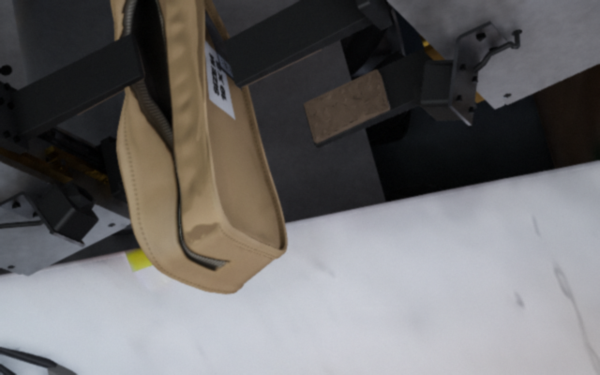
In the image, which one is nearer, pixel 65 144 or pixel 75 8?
pixel 65 144

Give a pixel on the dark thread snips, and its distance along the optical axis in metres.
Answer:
[14, 353], 1.144 metres

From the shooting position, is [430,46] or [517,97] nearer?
[430,46]

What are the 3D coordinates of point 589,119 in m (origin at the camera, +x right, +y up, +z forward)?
(0.306, 0.072, 1.849)

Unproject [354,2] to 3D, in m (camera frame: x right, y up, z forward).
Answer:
(0.026, 0.088, 0.830)

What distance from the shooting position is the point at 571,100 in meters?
1.92

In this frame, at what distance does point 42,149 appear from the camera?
3.165 ft

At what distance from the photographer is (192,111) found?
879 millimetres

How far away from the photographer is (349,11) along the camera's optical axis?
0.83 metres

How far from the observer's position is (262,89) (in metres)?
1.75

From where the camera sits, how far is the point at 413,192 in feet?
6.12

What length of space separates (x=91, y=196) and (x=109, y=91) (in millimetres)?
78

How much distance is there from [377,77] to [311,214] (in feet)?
2.55

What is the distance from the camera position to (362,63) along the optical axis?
75.10 inches

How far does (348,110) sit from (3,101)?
18.1cm

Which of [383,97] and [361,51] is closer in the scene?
[383,97]

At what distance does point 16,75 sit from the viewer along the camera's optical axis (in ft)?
5.73

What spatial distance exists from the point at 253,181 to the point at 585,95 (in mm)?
1005
